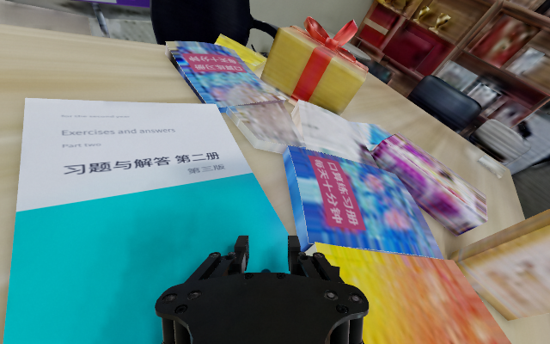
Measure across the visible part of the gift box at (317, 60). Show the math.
True size: about 21.2 cm
Opposite edges: (270, 50), (367, 72)
Size in the image = sqrt((367 - 270)^2 + (72 - 50)^2) = 99 px
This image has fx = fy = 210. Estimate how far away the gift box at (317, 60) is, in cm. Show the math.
Distance = focal length * true size / size in the image = 210 * 21.2 / 99 = 45.0 cm
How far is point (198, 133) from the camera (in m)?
0.261
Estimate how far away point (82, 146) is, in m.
0.193
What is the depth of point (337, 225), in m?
0.242
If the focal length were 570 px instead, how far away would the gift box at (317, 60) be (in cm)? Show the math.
Distance = focal length * true size / size in the image = 570 * 21.2 / 99 = 122.1 cm
